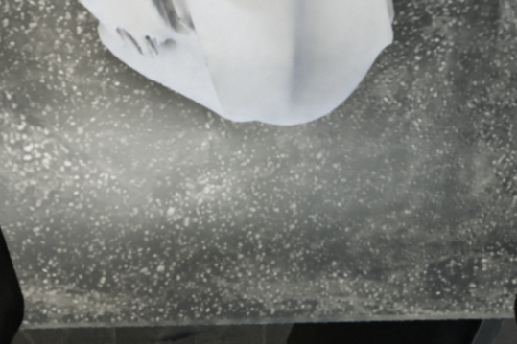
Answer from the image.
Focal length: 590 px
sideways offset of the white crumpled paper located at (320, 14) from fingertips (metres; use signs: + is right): 0.013
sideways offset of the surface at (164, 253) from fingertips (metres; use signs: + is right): -0.065
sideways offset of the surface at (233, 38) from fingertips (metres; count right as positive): -0.014
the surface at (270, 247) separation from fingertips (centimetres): 22.3
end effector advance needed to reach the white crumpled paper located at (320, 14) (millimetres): 103
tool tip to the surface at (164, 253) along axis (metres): 0.164
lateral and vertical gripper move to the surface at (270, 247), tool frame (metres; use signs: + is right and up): [-0.008, -0.144]
